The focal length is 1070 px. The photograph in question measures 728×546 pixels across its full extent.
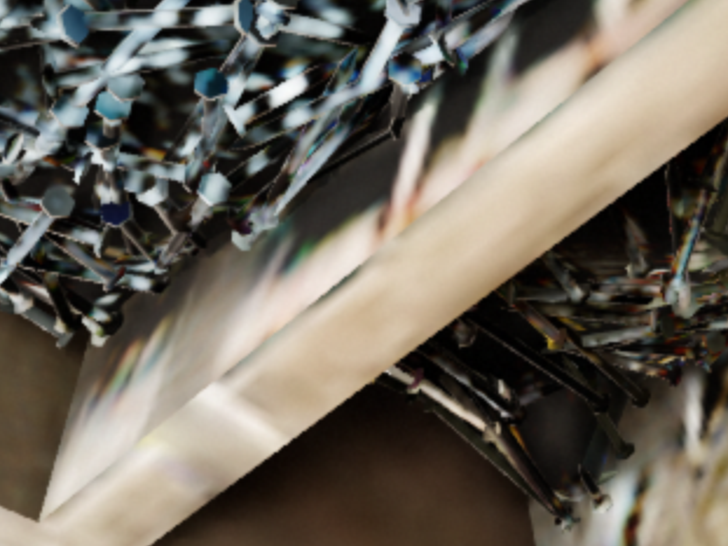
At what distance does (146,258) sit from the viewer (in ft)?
0.444

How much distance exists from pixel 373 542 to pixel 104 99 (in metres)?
0.088

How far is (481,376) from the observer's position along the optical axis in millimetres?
185

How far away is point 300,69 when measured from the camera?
105mm

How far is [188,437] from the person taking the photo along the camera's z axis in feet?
0.385

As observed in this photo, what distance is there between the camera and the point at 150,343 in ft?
0.429

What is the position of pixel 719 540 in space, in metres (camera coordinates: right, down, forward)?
(0.056, 0.042, 0.167)

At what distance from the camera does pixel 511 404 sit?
0.186m

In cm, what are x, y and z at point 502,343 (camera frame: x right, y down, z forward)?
(2.4, 1.2, 18.3)

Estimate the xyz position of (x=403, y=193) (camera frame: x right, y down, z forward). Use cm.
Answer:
(0.4, -0.8, 10.4)

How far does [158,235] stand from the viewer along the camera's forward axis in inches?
5.11

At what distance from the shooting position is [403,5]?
0.094 metres

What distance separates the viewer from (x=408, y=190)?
0.103 metres
